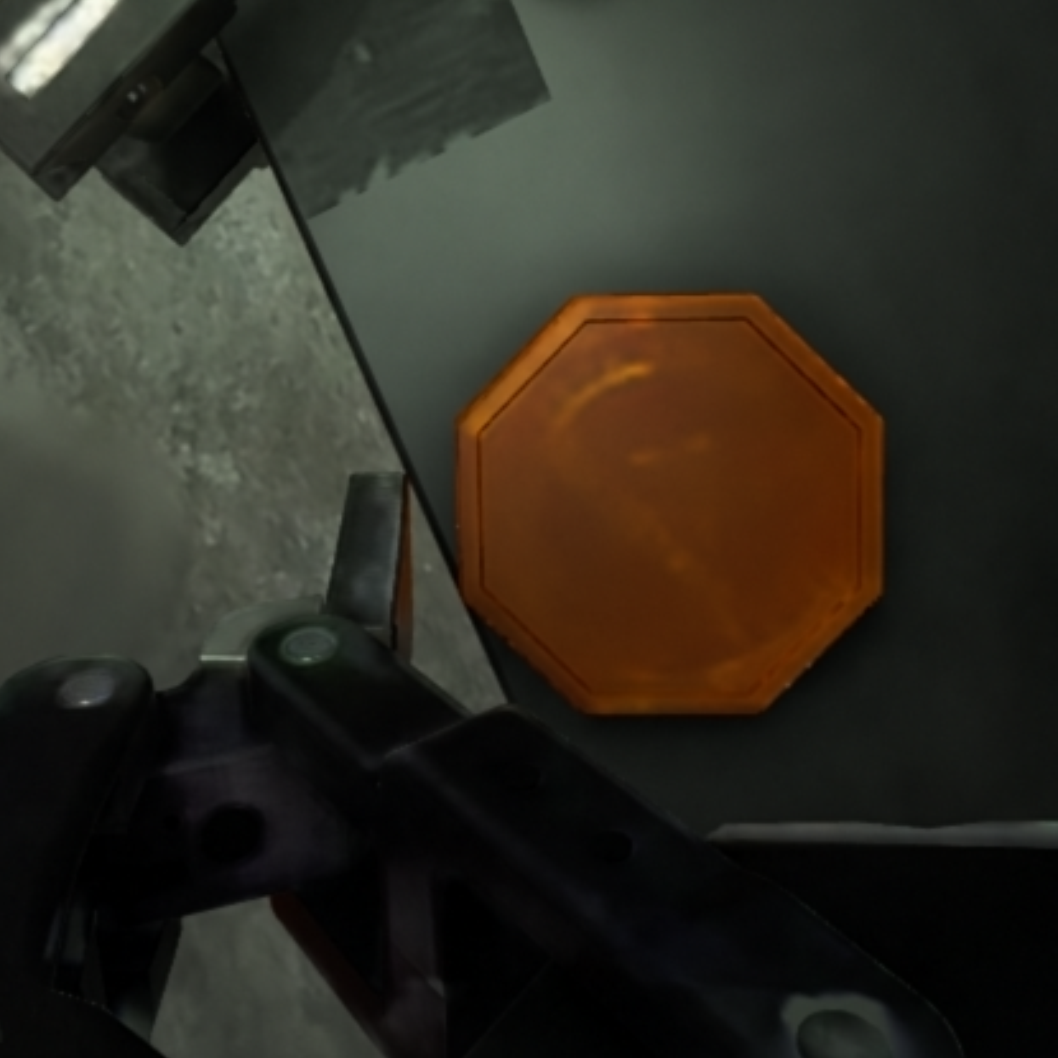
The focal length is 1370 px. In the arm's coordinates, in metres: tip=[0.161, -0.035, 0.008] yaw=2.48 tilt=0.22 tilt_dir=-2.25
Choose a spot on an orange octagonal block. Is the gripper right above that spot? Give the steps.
Orange octagonal block: pixel (671, 467)
Going straight down, the gripper lands at: (678, 460)
Error right in the image ≈ -0.002 m
Error up in the image ≈ -0.001 m
Image right, in the arm's axes = (cos(yaw), sin(yaw)) = (cos(2.48), sin(2.48)) = (-0.789, 0.614)
Image up, in the arm's axes = (-sin(yaw), cos(yaw)) = (-0.614, -0.789)
Move = error right × image right + error up × image up = -0.002 × (-0.789, 0.614) + (-0.001) × (-0.614, -0.789) = (0.002, 0.000) m
Goal = tip + move = (0.161, -0.035) + (0.002, 0.000) = (0.163, -0.035) m
Length of the move = √(0.002² + 0.000²) = 0.002 m
Lined up (within 0.02 m)? 0.002 < 0.02, so yes
